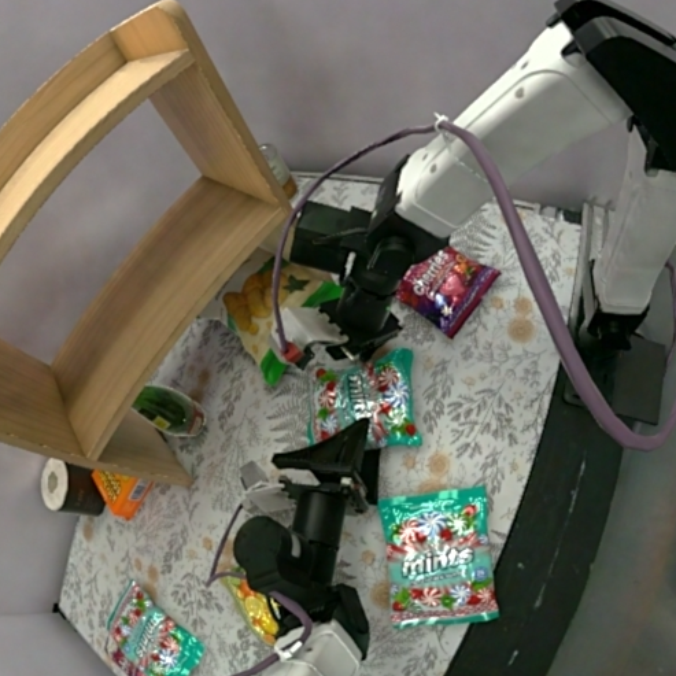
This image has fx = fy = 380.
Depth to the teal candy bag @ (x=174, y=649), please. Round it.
42 centimetres
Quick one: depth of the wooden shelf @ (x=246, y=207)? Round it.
44 centimetres
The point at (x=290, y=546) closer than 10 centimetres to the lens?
No
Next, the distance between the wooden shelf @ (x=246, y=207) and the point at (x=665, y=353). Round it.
62 centimetres
